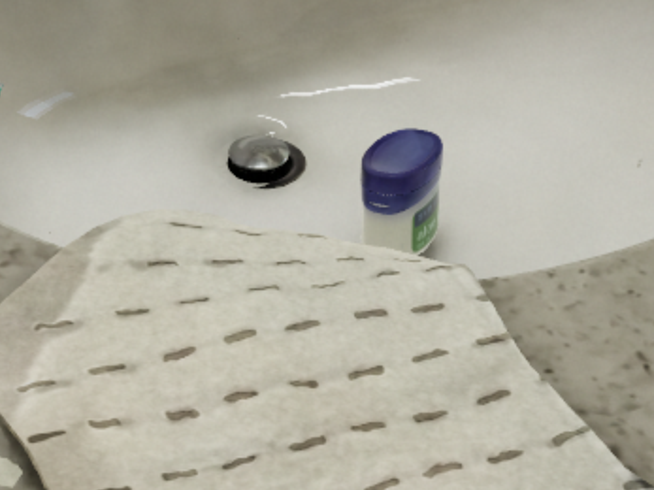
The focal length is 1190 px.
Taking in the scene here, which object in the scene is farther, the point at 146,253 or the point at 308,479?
the point at 146,253

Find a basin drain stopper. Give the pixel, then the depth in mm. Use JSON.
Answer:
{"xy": [253, 163], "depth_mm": 693}

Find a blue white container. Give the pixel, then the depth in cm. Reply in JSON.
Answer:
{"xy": [387, 170], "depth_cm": 57.7}

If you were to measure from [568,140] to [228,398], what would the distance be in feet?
1.277

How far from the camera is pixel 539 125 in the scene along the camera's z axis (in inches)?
27.55

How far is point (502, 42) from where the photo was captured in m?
0.733

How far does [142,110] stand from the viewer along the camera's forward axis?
705 mm

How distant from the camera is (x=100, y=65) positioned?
2.253ft

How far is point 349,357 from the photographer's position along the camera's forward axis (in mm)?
362

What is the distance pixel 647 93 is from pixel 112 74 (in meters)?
0.301

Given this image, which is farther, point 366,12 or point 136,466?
point 366,12

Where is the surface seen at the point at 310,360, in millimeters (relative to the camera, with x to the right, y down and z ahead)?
(-5, 35, 360)

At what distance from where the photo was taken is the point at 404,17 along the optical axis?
0.748 metres

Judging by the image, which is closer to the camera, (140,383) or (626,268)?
(140,383)

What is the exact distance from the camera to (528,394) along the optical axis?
1.157ft

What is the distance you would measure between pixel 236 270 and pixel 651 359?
0.434 feet

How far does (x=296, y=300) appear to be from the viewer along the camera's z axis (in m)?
0.379

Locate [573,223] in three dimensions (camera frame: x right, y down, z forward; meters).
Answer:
(0.127, -0.011, 0.629)

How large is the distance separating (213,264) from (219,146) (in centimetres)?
33.7
